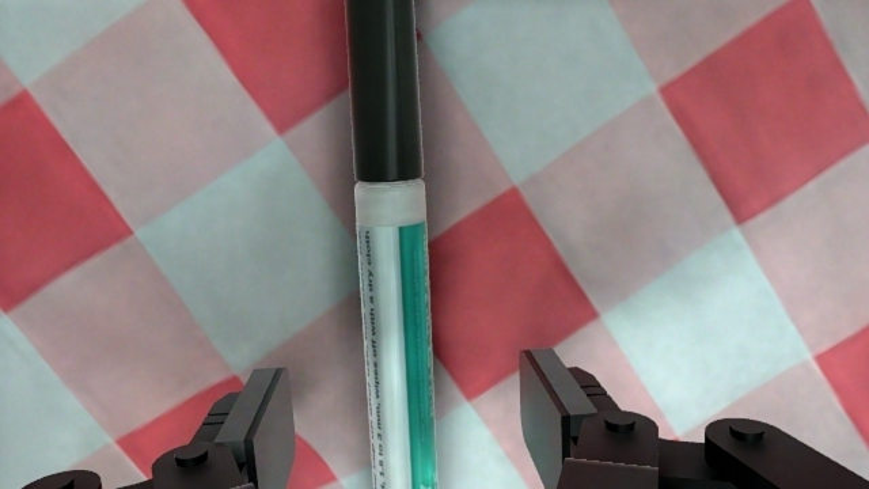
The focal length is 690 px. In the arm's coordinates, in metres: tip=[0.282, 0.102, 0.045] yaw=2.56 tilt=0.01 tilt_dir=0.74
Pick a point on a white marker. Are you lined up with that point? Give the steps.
White marker: at (397, 241)
Going straight down, the gripper lands at: (406, 389)
Offset right in the image ≈ -0.001 m
Offset up in the image ≈ 0.036 m
Image right, in the arm's axes = (cos(yaw), sin(yaw)) = (cos(2.56), sin(2.56)) = (-0.836, 0.549)
Image up, in the arm's axes = (-sin(yaw), cos(yaw)) = (-0.549, -0.836)
Move = offset right × image right + offset up × image up = -0.001 × (-0.836, 0.549) + 0.036 × (-0.549, -0.836) = (-0.019, -0.031) m
Target = tip + move = (0.282, 0.102) + (-0.019, -0.031) = (0.263, 0.071) m
Distance to move = √((-0.019)² + (-0.031)²) = 0.036 m
Lined up (within 0.02 m)? 0.036 ≥ 0.02, so no
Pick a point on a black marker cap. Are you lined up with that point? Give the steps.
Black marker cap: at (397, 90)
Going straight down, the gripper lands at: (406, 389)
Offset right in the image ≈ 0.002 m
Offset up in the image ≈ 0.068 m
Image right, in the arm's axes = (cos(yaw), sin(yaw)) = (cos(2.56), sin(2.56)) = (-0.836, 0.549)
Image up, in the arm's axes = (-sin(yaw), cos(yaw)) = (-0.549, -0.836)
Move = offset right × image right + offset up × image up = 0.002 × (-0.836, 0.549) + 0.068 × (-0.549, -0.836) = (-0.039, -0.056) m
Target = tip + move = (0.282, 0.102) + (-0.039, -0.056) = (0.243, 0.046) m
Distance to move = √((-0.039)² + (-0.056)²) = 0.068 m
Lined up (within 0.02 m)? 0.068 ≥ 0.02, so no
